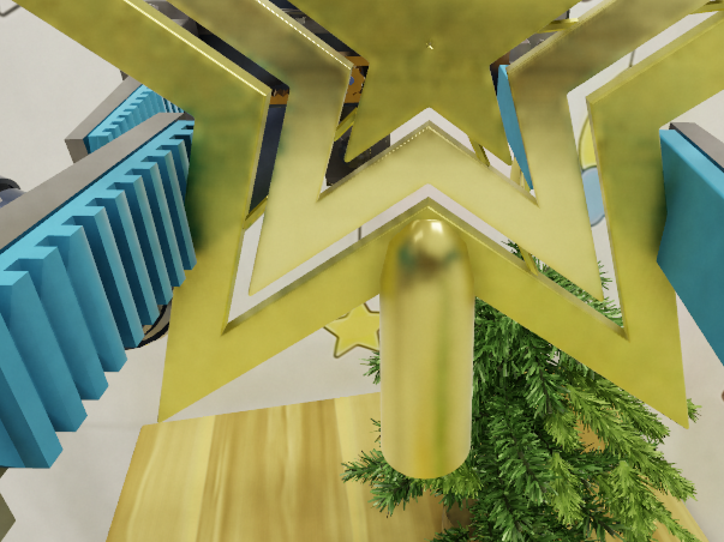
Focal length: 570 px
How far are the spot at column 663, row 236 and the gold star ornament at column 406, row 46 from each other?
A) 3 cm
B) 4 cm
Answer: B
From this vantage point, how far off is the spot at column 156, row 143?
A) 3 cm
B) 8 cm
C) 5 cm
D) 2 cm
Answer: B
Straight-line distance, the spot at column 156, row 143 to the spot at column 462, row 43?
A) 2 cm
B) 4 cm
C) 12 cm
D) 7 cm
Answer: B
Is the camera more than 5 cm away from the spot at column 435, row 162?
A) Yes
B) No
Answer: A
